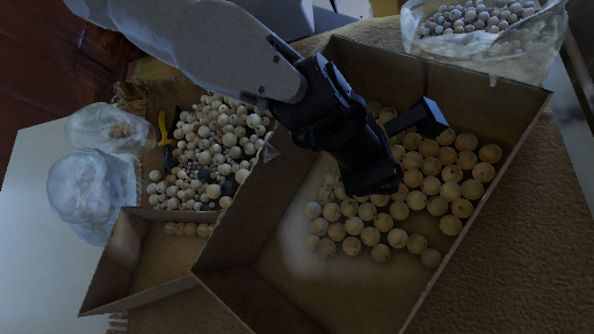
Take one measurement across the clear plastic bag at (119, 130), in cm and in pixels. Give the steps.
Actual size ≈ 20.7 cm
Opposite edges: (66, 120), (156, 138)
Size in the image = sqrt((156 - 66)^2 + (138 - 120)^2) = 92 px
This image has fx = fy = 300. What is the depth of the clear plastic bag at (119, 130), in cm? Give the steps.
Distance = focal length * actual size / size in the image = 300 * 20.7 / 92 = 67.5 cm
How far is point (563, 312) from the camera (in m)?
0.374
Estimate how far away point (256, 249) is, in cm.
52.3
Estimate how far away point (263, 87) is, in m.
0.277
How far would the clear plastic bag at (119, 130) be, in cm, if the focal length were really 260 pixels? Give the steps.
Distance = focal length * actual size / size in the image = 260 * 20.7 / 92 = 58.5 cm
